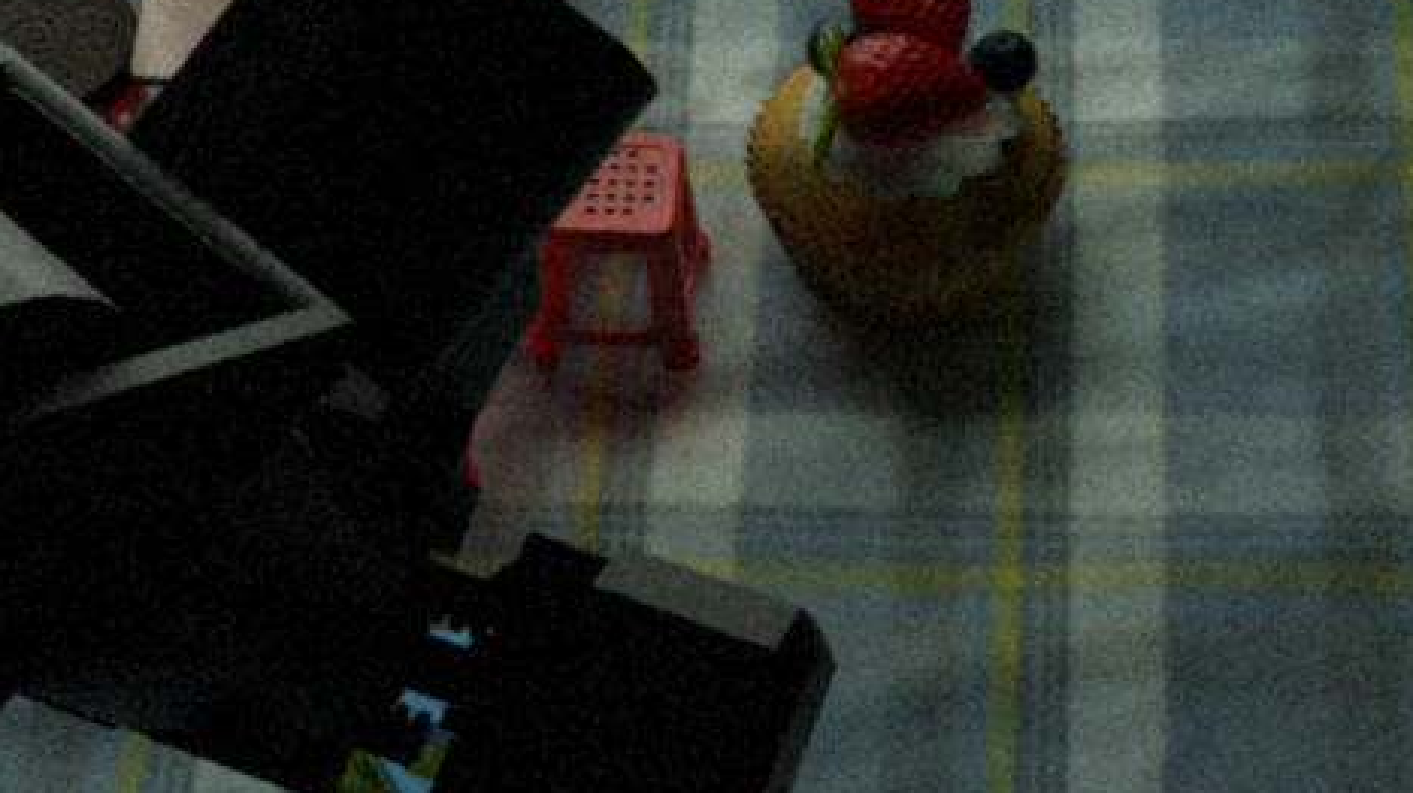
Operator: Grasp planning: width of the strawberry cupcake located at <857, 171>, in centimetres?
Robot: The strawberry cupcake located at <857, 171> measures 6.7 centimeters across.
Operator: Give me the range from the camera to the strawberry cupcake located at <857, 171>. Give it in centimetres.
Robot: From where the picture was taken, the strawberry cupcake located at <857, 171> is about 74.2 centimeters away.
